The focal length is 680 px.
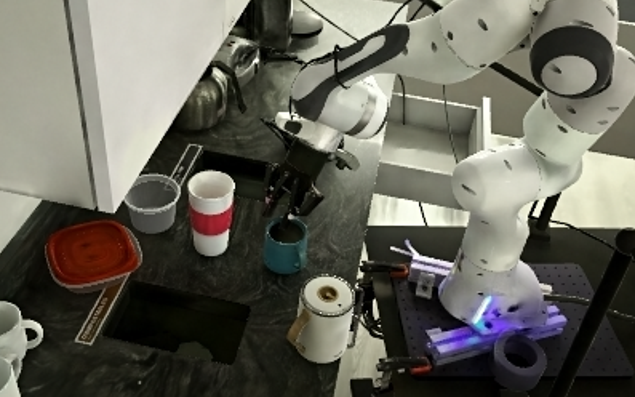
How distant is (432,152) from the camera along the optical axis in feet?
6.611

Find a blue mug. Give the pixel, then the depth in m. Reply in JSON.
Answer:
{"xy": [291, 240], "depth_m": 1.386}

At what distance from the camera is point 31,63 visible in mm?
666

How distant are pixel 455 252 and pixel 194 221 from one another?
0.654 meters

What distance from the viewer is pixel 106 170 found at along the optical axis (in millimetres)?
736

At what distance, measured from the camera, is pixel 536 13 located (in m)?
0.938

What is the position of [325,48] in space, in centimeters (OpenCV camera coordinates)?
(2.4, -46.1, 209.3)

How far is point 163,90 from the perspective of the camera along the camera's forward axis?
86.6 centimetres

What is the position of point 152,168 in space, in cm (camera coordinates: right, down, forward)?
(-38.2, -6.9, 156.7)

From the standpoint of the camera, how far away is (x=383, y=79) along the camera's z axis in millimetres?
1983

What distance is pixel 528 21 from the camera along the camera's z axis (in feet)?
3.086

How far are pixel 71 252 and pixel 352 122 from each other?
0.584 meters

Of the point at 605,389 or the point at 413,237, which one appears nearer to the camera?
the point at 605,389

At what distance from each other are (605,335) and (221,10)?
1036 millimetres

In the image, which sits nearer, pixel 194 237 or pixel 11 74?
pixel 11 74

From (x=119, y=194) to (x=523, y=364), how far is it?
0.946m

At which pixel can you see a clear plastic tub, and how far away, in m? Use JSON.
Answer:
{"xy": [146, 212], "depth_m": 1.352}

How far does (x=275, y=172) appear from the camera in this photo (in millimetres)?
1351

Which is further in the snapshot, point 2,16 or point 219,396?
point 219,396
